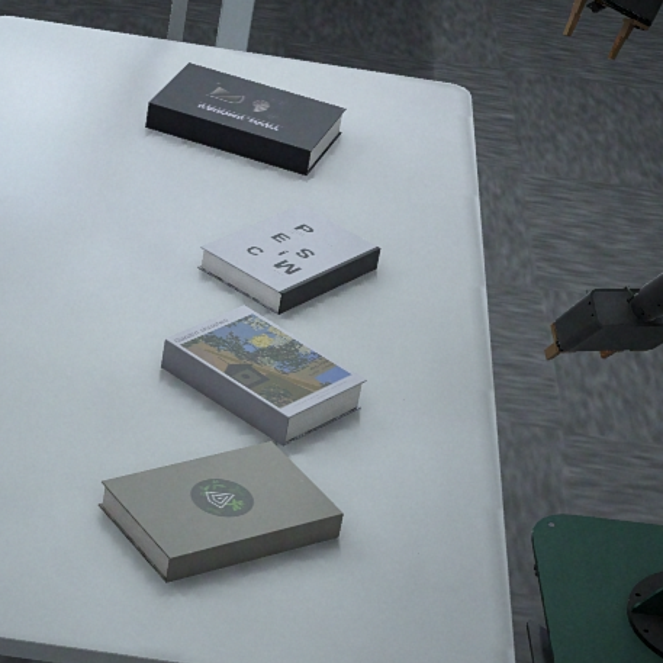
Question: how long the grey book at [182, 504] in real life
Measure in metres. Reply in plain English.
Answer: Estimated 0.25 m.

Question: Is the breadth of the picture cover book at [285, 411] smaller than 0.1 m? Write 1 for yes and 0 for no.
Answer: 0

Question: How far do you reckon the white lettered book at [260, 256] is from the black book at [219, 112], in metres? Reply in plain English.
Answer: Roughly 0.42 m.

